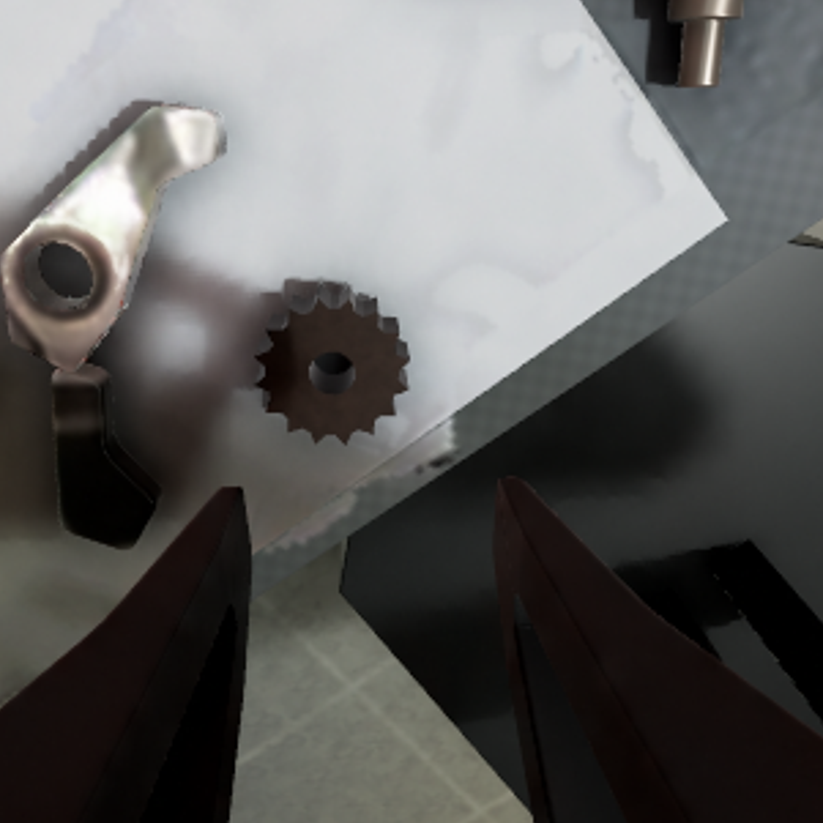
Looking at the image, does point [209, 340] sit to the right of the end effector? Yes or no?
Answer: No
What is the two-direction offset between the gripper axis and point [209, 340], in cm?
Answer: Left by 3.3 cm and down by 1.3 cm
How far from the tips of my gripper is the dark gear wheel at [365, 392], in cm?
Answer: 5.4 cm
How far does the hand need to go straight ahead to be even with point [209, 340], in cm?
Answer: 6.5 cm
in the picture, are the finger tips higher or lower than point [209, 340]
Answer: Lower
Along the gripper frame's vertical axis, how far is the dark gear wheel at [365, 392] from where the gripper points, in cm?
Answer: Down by 1.7 cm
